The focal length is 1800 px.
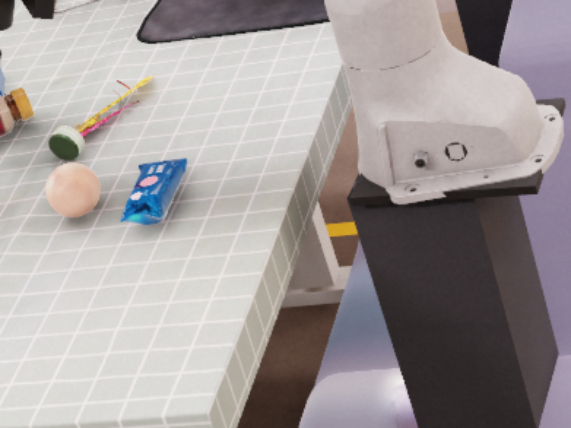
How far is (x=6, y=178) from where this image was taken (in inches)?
86.28

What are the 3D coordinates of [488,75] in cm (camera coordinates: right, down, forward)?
(21.2, -14.5, 189.0)

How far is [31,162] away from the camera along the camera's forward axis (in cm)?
220.7

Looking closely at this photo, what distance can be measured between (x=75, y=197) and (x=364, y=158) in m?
0.34

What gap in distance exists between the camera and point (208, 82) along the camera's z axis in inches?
88.89

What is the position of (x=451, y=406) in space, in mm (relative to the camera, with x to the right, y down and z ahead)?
(190, 220, 2071)

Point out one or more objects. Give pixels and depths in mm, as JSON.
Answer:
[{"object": "blue snack packet", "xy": [158, 183], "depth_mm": 2004}, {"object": "pinkish ovoid", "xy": [69, 193], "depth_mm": 2024}]

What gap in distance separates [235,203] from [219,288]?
161 mm

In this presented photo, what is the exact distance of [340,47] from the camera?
1869 mm

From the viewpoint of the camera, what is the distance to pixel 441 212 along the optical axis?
191.4 centimetres

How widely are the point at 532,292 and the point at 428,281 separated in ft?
0.53

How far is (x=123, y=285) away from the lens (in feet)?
6.28

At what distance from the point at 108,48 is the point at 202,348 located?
2.457 ft

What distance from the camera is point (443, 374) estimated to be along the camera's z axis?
204.7 centimetres

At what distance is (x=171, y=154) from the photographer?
2.13 meters
